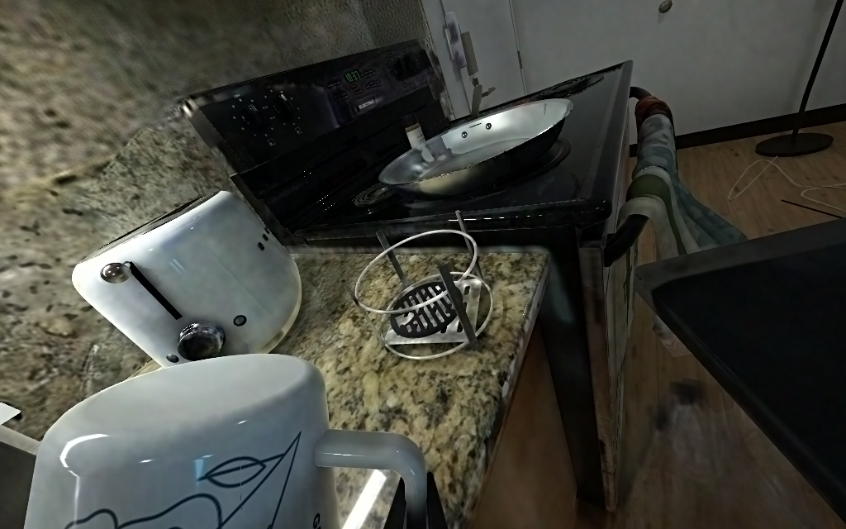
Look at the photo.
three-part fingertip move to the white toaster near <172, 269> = 10.2 in to the left / 3.5 in up / 6.8 in forward
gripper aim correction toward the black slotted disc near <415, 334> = 0.2 in to the left / 1.0 in up
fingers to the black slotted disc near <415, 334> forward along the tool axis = 6.3 in
